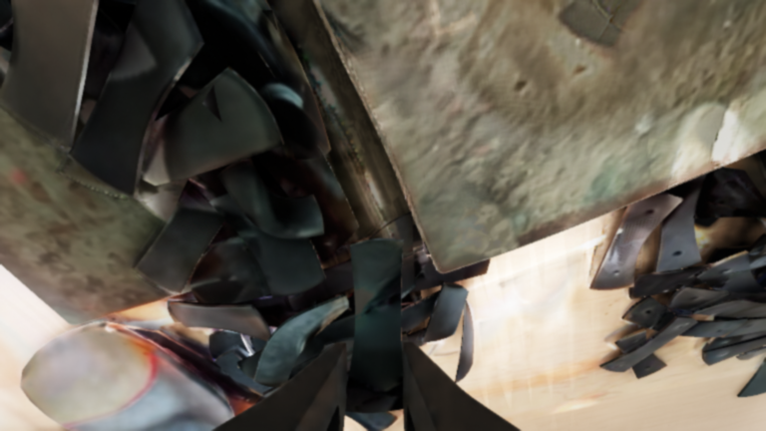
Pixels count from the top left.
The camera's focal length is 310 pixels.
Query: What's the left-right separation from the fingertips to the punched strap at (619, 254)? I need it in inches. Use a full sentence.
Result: The side-to-side move that centers the gripper on the punched strap at (619, 254) is 4.7 in right.
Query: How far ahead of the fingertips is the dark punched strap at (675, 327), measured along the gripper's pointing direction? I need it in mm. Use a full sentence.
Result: To be level with the dark punched strap at (675, 327), the gripper must still advance 82 mm.
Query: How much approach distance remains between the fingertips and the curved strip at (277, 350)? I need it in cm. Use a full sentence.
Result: The gripper's remaining advance to be level with the curved strip at (277, 350) is 3.8 cm.
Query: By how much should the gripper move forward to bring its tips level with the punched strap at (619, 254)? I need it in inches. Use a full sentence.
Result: Counting only the direction the gripper points, the punched strap at (619, 254) is ahead of the jaw tips by 2.9 in.
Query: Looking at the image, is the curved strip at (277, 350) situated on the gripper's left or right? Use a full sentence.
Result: Relative to my fingers, the curved strip at (277, 350) is on my left.
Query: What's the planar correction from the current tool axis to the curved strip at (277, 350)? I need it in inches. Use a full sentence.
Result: The sideways and vertical offset from the gripper's axis to the curved strip at (277, 350) is 1.6 in left and 1.0 in down.
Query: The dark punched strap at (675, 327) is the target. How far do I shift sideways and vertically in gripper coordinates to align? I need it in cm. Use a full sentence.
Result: The alignment correction needed for the dark punched strap at (675, 327) in the end effector's frame is 16.4 cm right and 4.1 cm down.
